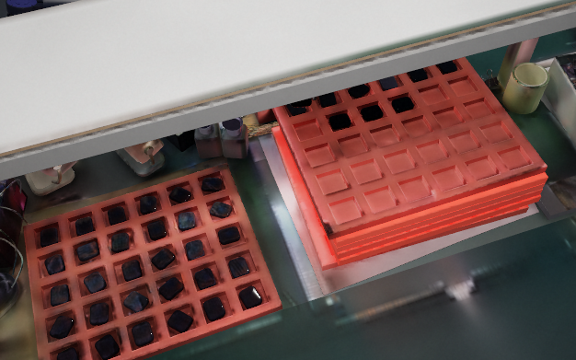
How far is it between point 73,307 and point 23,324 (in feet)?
0.330

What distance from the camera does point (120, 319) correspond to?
3.527 ft

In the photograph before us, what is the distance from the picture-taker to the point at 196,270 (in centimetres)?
114.1

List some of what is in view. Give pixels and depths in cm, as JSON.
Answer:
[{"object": "yellow cup", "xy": [525, 75], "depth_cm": 135.0}, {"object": "full red cell tray", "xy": [225, 288], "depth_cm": 110.3}]

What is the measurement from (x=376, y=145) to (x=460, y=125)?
0.178 meters

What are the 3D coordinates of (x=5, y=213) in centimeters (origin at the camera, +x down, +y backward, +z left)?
(6.6, -116.2, 56.0)

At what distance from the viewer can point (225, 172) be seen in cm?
126.3

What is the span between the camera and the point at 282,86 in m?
0.759

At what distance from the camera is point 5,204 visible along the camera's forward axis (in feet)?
3.811

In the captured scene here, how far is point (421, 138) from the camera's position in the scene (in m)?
1.163

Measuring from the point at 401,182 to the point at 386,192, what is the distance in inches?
1.37

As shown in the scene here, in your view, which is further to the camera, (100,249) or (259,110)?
(100,249)

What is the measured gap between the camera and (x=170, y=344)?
1044 mm

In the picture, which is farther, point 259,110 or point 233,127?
point 233,127

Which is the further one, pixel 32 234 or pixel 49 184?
pixel 49 184

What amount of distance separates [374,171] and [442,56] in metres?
0.363

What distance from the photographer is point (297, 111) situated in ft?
3.998

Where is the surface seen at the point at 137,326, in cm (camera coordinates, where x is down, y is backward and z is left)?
(26.8, -107.0, 27.5)
